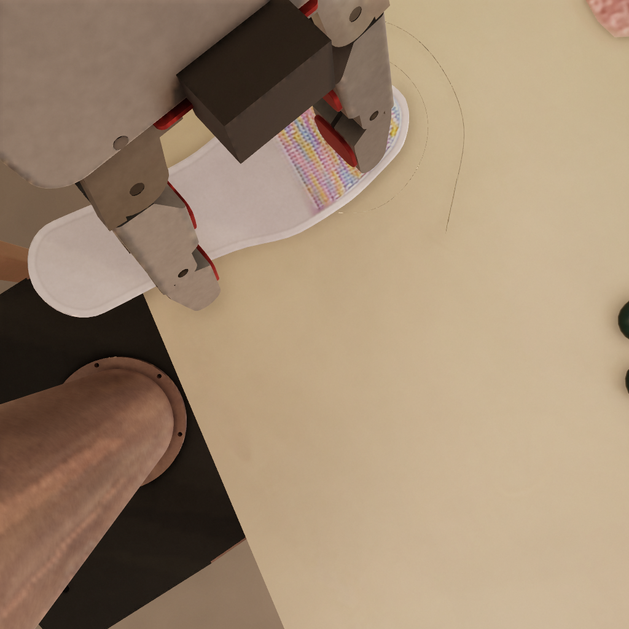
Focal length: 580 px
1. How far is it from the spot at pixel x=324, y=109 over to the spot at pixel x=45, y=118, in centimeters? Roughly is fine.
Roughly 18 centimetres.
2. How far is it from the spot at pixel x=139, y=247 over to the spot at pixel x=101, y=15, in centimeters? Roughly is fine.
Roughly 11 centimetres.
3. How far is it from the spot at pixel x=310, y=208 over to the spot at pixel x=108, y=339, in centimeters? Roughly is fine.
Roughly 57 centimetres.
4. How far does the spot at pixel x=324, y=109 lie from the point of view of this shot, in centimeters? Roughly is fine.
Roughly 30 centimetres.
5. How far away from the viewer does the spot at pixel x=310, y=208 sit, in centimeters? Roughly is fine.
Roughly 36 centimetres.
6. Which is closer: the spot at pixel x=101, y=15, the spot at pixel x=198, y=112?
The spot at pixel x=101, y=15.
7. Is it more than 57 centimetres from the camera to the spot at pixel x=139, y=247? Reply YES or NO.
NO.
